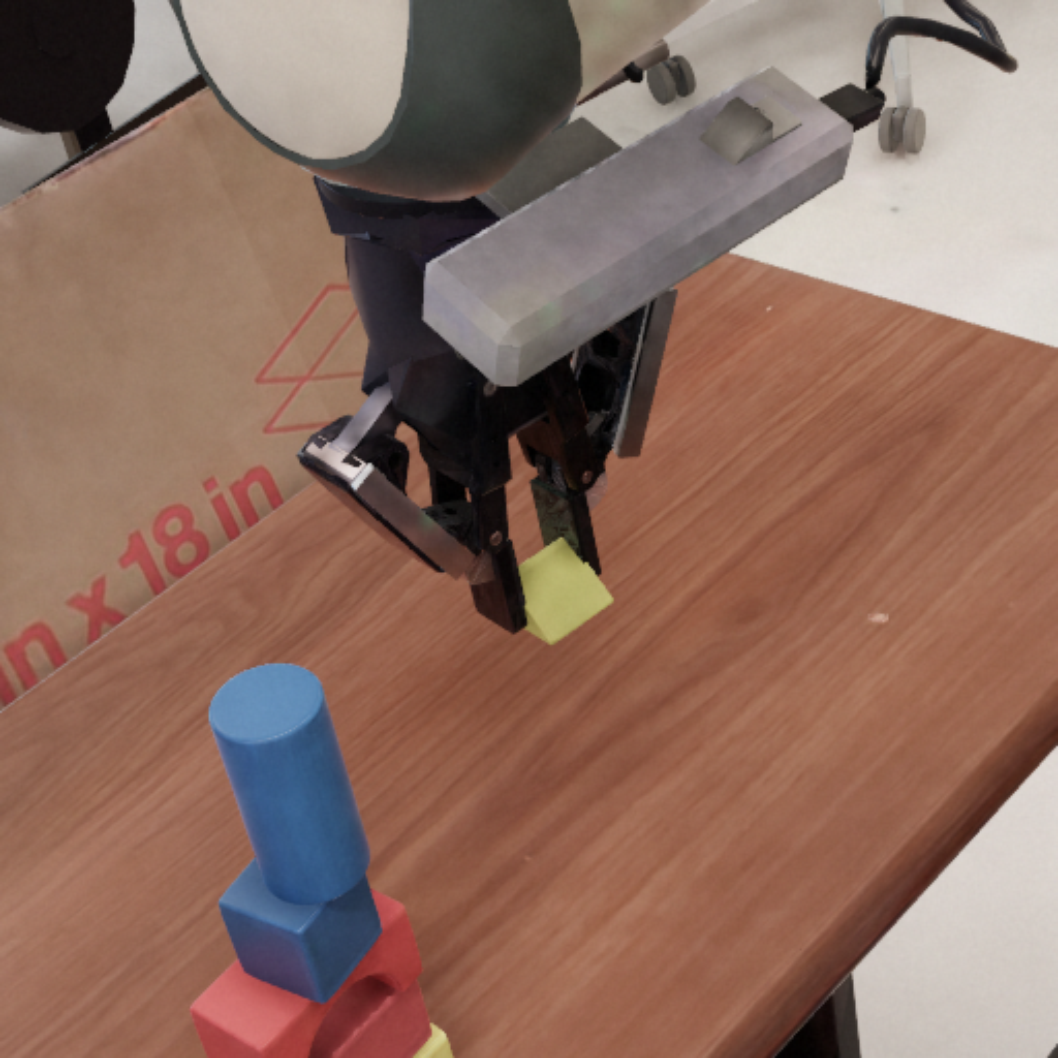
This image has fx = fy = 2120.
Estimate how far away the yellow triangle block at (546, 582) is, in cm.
70.7
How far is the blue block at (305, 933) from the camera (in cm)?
58.6
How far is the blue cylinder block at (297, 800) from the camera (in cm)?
57.7
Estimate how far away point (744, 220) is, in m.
0.57
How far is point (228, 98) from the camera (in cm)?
46.0
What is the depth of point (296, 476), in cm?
94.8
